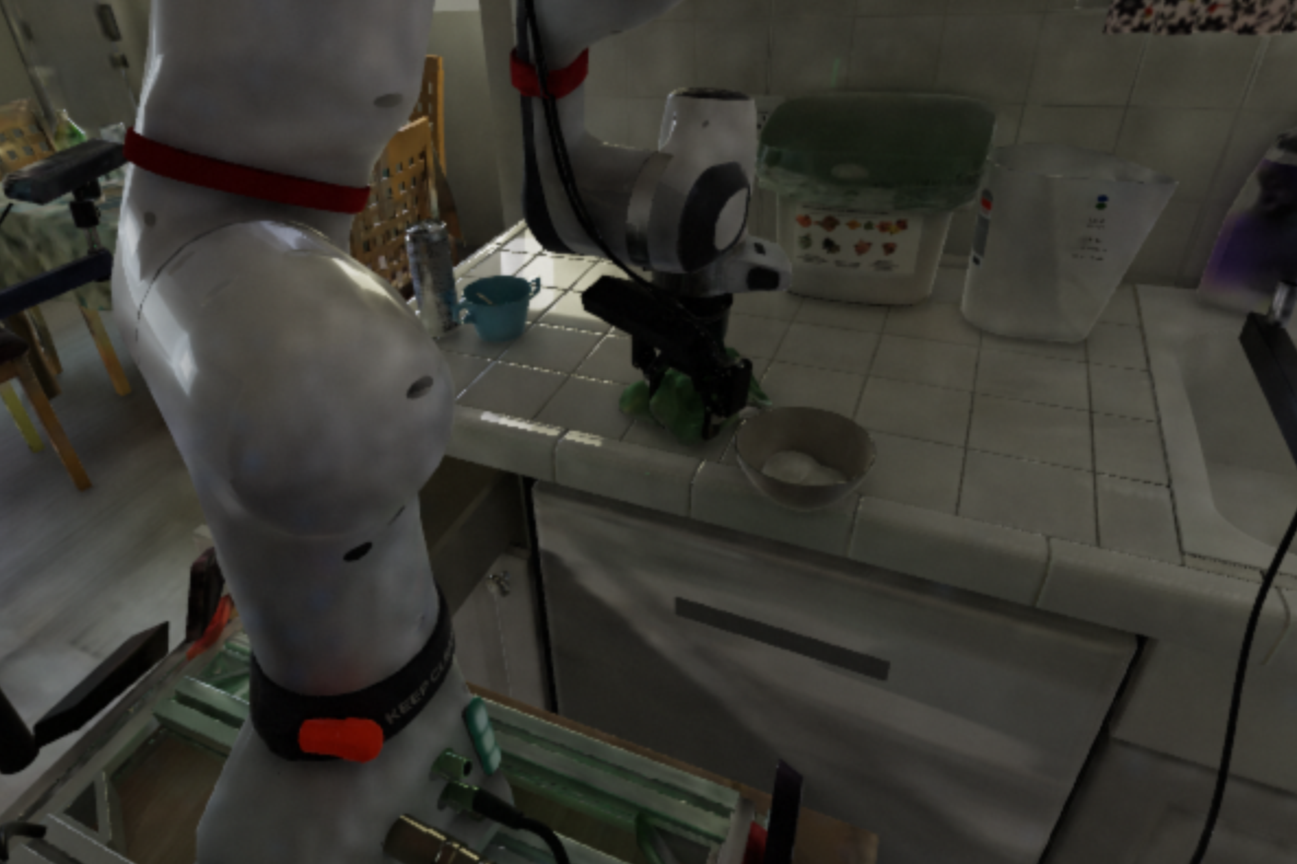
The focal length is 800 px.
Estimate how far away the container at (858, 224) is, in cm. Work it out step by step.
Physical span ≈ 28.5 cm
Opposite edges: (868, 306), (878, 92)
Span in the image = √((878 − 868)² + (306 − 92)²) = 214 px
Distance from the camera = focal length × physical span / span in the image = 800 × 28.5 / 214 = 106.5 cm
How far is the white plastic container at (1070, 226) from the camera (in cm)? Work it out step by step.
Physical span ≈ 23.1 cm
Opposite edges: (1053, 340), (1085, 147)
Span in the image = √((1085 − 1053)² + (340 − 147)²) = 196 px
Distance from the camera = focal length × physical span / span in the image = 800 × 23.1 / 196 = 94.3 cm
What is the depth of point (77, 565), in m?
2.191
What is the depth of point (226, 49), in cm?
29.2
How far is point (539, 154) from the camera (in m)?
0.649
